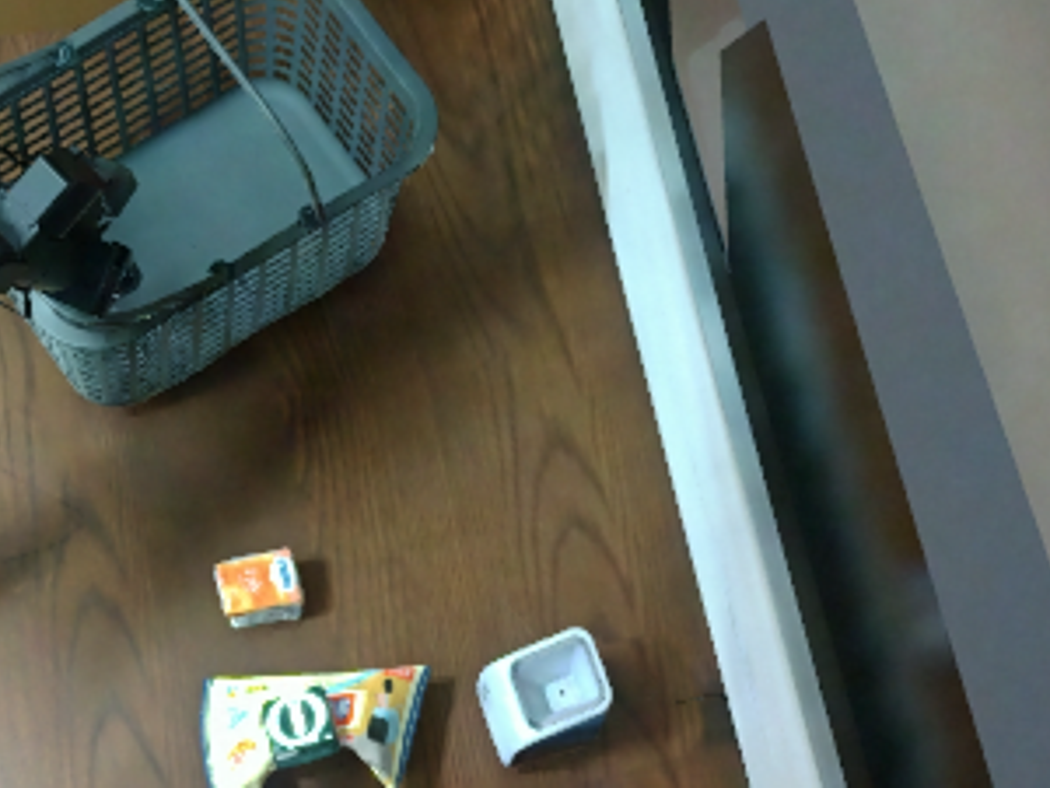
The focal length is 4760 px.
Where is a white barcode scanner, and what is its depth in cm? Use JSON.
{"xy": [526, 702], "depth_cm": 443.5}
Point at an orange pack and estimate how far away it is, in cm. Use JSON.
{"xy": [267, 586], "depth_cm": 449.6}
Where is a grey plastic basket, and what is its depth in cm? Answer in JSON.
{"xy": [232, 173], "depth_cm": 471.2}
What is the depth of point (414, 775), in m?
4.468
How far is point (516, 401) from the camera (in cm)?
463.2
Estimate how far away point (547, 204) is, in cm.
472.3
